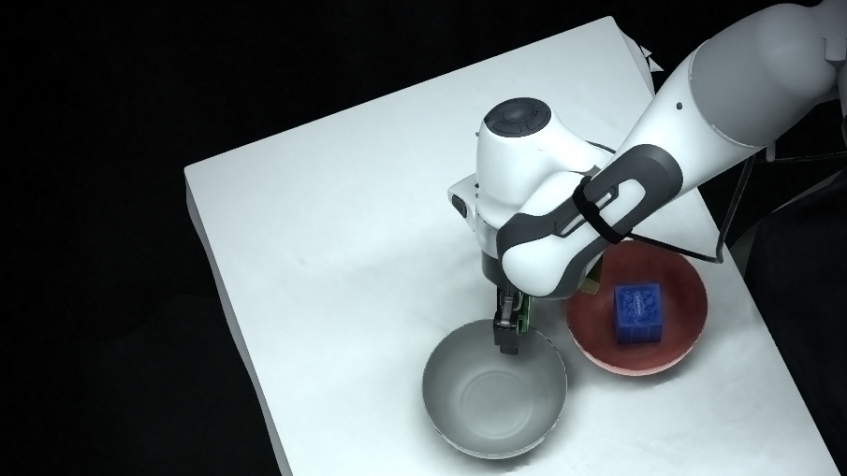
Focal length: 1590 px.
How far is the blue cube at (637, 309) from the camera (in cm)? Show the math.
True size ≈ 7.3 cm
Edge pixels: (635, 285), (640, 343)
Size in the image = √((640 − 635)² + (343 − 285)²) = 58 px
Depth = focal length × true size ÷ size in the image = 1590 × 7.3 ÷ 58 = 200.1 cm
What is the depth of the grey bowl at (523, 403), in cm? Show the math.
True size ≈ 17.1 cm
Edge pixels: (423, 374), (564, 404)
Size in the image = √((564 − 423)² + (404 − 374)²) = 144 px
Depth = focal length × true size ÷ size in the image = 1590 × 17.1 ÷ 144 = 188.8 cm
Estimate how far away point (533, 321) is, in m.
1.97
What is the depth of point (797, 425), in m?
1.90
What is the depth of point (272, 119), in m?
2.43
